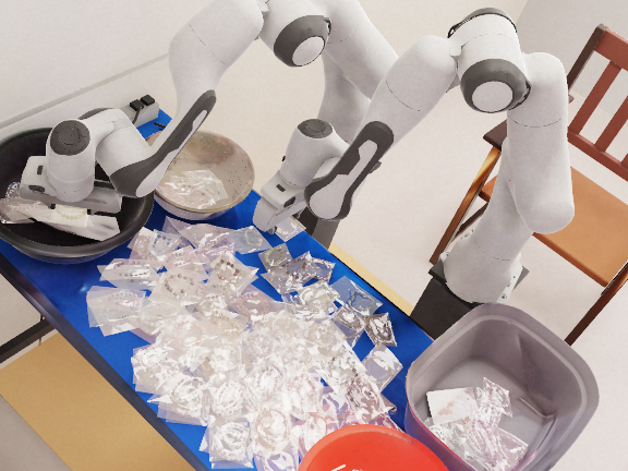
Between the orange round basket seen at x=355, y=445 and the gray plastic bin seen at x=453, y=361, the lens is nearest to the orange round basket.
Between the heaped bagged bracelet seen at x=153, y=306 and the armchair seen at x=603, y=217, the lens is nearest to the heaped bagged bracelet.
From the viewpoint of this photo, the flat whitish rectangle seen at x=443, y=403 is 1.65 m away.
In camera coordinates, the surface at x=43, y=249 has a depth of 1.54 m.
Measured from the camera, the surface at x=346, y=9 is 1.56 m away.
Going straight from the heaped bagged bracelet seen at x=153, y=306 to the gray plastic bin seen at x=453, y=361 covers 0.63 m.
